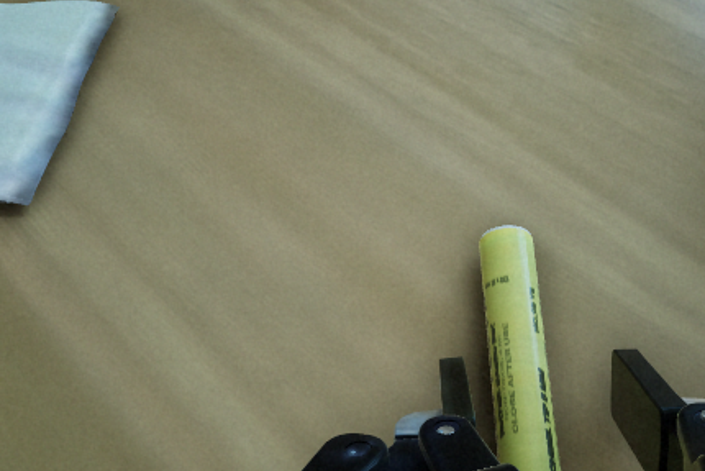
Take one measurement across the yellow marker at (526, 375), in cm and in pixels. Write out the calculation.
Real span: about 1.7 cm
Edge pixels: (491, 380), (548, 373)
Span in pixels = sqrt((548 - 491)^2 + (380 - 373)^2) = 57 px
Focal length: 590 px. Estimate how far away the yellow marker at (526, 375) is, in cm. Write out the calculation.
Depth = focal length * real span / span in pixels = 590 * 1.7 / 57 = 17.6 cm
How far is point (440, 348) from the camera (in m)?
0.193
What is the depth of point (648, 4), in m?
0.279
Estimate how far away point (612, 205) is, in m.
0.220
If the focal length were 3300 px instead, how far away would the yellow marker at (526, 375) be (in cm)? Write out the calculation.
Depth = focal length * real span / span in pixels = 3300 * 1.7 / 57 = 98.4 cm
